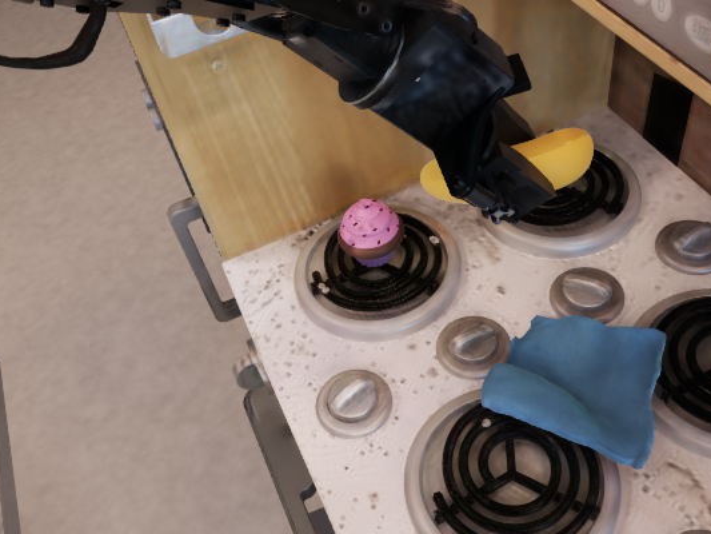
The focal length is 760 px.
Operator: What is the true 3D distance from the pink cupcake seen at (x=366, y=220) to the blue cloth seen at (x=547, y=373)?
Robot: 16.8 cm
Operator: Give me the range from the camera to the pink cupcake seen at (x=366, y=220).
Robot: 55.9 cm
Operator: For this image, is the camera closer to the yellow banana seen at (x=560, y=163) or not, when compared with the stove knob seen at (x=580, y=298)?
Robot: yep
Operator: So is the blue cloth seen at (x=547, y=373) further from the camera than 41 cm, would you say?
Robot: yep
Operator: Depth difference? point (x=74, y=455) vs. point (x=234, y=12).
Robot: 98.7 cm
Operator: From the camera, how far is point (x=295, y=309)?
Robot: 60.2 cm
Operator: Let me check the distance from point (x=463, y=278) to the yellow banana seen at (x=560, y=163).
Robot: 24.7 cm
